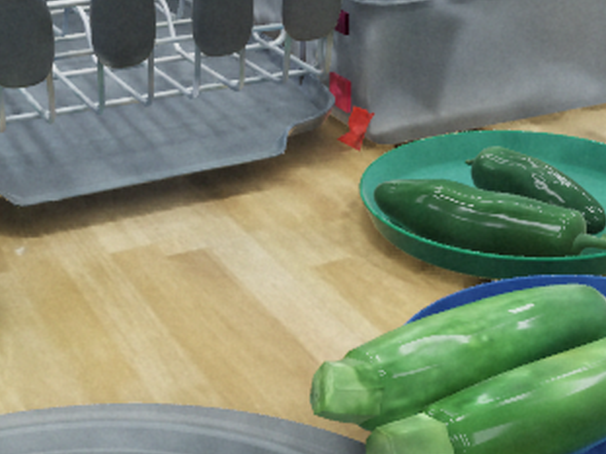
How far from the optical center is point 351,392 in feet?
1.360

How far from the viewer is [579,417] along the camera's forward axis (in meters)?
0.426

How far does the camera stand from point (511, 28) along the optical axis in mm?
797

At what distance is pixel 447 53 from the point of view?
0.781m

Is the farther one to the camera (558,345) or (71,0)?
(71,0)

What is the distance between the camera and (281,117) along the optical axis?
0.773m

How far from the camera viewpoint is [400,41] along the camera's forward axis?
2.504 ft

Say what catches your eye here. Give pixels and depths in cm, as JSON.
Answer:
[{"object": "dish drying rack", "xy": [92, 90], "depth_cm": 81.7}, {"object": "zucchini", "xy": [515, 427], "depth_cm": 40.9}]

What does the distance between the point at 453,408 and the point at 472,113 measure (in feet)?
1.395

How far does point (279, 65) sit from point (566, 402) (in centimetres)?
48.6

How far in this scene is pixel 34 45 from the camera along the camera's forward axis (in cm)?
64.7

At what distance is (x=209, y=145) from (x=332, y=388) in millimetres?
346

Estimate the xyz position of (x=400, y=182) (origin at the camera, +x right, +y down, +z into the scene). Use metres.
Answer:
(0.055, -0.025, 0.652)

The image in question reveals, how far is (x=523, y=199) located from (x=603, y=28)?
0.880 ft

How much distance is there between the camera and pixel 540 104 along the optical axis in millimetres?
827

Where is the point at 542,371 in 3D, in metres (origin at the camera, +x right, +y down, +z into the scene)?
(0.090, 0.054, 0.436)
